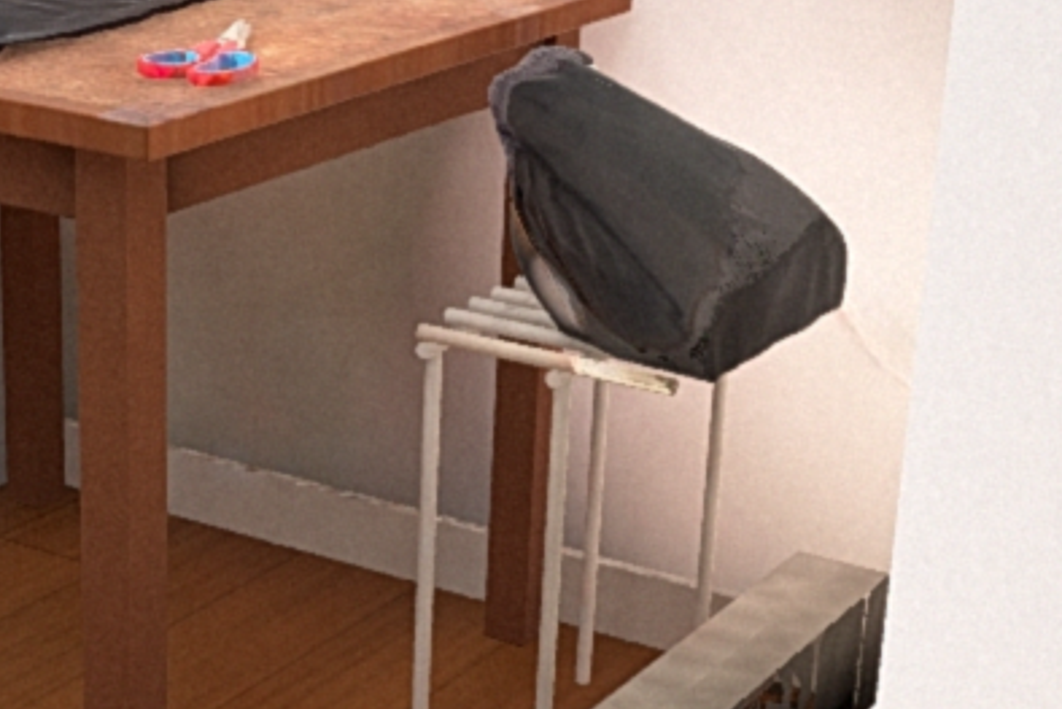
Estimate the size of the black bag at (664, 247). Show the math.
Real span: about 24.5 cm
Opposite edges: (504, 150), (802, 331)
Span in pixels = sqrt((802 - 504)^2 + (331 - 150)^2) = 349 px
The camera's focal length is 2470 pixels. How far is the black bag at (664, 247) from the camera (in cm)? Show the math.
Depth = focal length * real span / span in pixels = 2470 * 24.5 / 349 = 173.4 cm
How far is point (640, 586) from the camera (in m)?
2.162
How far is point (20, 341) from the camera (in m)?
2.383
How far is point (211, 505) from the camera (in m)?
2.401
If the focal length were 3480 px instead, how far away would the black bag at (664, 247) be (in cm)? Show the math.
Depth = focal length * real span / span in pixels = 3480 * 24.5 / 349 = 244.3 cm
